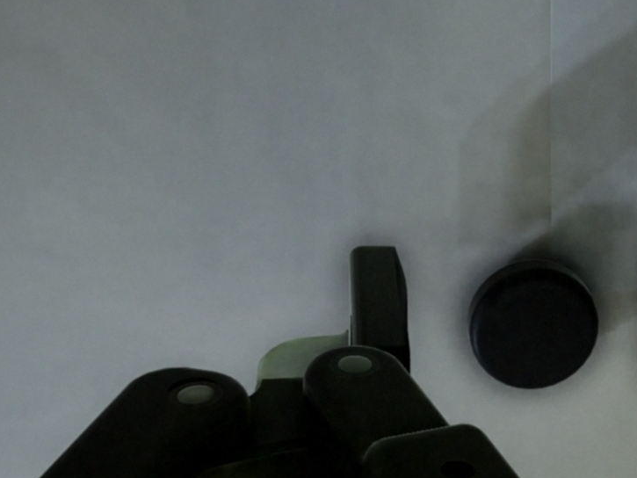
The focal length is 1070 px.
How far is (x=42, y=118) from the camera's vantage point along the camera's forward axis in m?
0.17

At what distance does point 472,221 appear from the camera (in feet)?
0.58

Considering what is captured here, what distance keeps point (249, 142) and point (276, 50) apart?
1.5cm

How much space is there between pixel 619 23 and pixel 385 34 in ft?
0.12

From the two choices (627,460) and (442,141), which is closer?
(442,141)

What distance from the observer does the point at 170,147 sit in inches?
6.73

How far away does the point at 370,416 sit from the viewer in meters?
0.11

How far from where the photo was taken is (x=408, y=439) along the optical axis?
100 millimetres

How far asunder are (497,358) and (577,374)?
19 millimetres

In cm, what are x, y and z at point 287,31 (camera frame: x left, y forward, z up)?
(0.5, 16.4, 3.2)

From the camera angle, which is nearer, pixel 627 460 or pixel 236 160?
pixel 236 160

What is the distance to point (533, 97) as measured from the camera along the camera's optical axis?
6.61 inches

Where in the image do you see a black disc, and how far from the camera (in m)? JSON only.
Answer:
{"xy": [532, 314], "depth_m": 0.173}

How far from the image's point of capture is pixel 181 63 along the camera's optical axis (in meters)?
0.17

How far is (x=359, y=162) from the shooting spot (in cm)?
17.2

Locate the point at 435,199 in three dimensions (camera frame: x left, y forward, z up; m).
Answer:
(-0.019, 0.174, 0.007)
